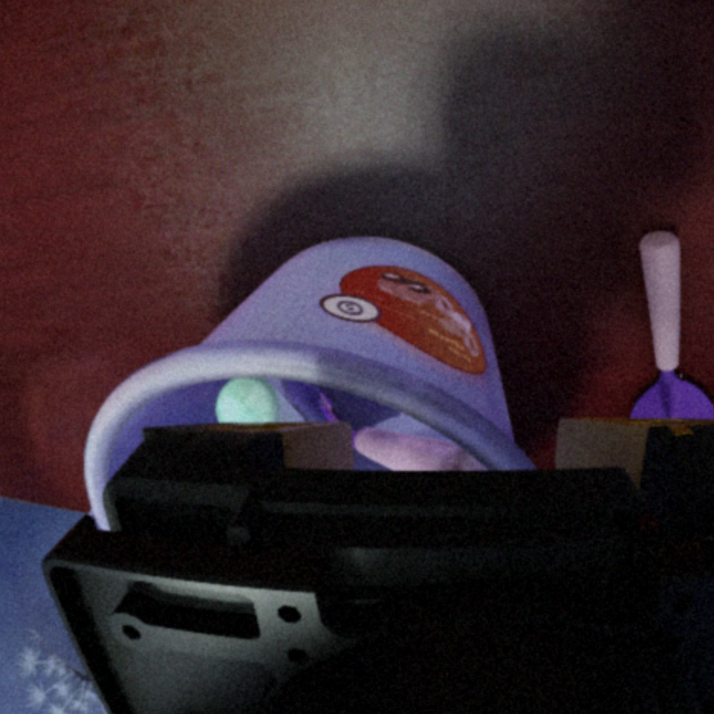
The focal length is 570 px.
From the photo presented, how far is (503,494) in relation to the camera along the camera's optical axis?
0.063 m

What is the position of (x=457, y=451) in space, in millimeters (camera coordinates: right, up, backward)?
(39, -37, -221)

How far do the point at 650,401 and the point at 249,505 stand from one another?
0.357 meters

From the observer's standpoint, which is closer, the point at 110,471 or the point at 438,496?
the point at 438,496

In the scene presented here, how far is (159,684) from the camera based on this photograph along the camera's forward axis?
0.066 meters

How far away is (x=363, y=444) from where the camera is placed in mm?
297

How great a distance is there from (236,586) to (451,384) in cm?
17.3

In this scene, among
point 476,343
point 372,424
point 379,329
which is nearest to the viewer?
point 379,329

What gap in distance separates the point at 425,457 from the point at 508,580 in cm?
18.1

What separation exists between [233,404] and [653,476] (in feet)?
0.499

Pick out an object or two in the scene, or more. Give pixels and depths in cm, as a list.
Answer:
- purple pink pointed trowel (652, 248): 28.1 cm

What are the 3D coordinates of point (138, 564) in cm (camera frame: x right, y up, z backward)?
(-2.4, -2.2, -5.5)

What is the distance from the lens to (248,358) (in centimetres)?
18.2

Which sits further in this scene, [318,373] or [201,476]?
[318,373]

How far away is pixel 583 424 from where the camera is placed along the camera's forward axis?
0.125 meters

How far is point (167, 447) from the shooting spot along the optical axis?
0.079 meters

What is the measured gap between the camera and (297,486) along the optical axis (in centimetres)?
6.8

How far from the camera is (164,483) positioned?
70 mm
